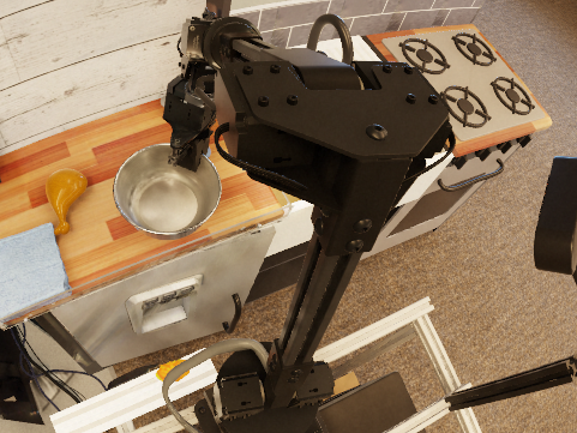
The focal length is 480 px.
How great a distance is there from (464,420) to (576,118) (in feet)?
5.75

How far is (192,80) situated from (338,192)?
12.15 inches

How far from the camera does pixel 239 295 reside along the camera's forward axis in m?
0.83

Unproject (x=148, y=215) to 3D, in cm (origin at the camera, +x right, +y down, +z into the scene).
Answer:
(-16.0, -0.3, 53.5)

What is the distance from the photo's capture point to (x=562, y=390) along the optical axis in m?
1.21

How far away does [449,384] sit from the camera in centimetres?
60.2

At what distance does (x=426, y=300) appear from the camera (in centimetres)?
62.7

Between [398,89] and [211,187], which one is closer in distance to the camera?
[398,89]

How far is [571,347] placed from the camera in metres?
1.28

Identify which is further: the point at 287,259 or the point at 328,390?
the point at 287,259

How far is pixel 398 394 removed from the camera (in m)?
0.64

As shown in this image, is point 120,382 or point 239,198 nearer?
point 120,382

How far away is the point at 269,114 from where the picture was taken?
18.3 cm

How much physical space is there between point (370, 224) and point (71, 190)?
453 mm

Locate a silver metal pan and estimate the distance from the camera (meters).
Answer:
(174, 196), 0.554 meters

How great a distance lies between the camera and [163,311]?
2.616ft

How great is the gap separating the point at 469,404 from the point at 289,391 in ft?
0.94

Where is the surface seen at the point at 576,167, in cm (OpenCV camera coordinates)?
(18.0, -3.8, 26.6)
